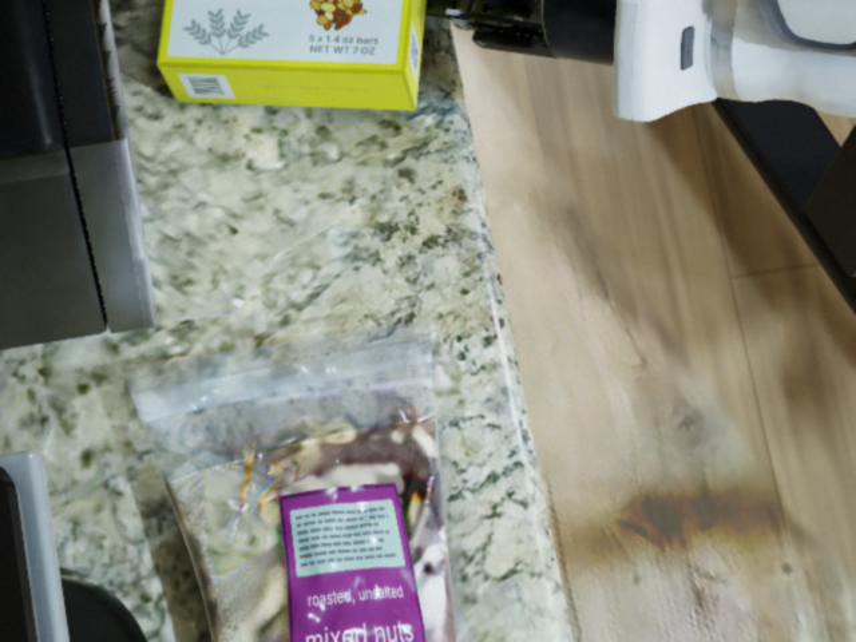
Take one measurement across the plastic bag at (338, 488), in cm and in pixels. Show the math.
Physical size ≈ 13.8 cm
Edge pixels: (171, 503), (441, 480)
Apparent size = √((441 - 171)² + (503 - 480)²) = 271 px
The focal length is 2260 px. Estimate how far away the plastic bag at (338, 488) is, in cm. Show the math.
Depth = focal length × physical size / apparent size = 2260 × 13.8 / 271 = 115.1 cm
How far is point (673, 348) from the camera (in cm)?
212.5
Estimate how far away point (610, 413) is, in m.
2.10
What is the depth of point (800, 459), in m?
2.10
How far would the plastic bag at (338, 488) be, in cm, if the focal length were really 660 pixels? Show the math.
Depth = focal length × physical size / apparent size = 660 × 13.8 / 271 = 33.6 cm
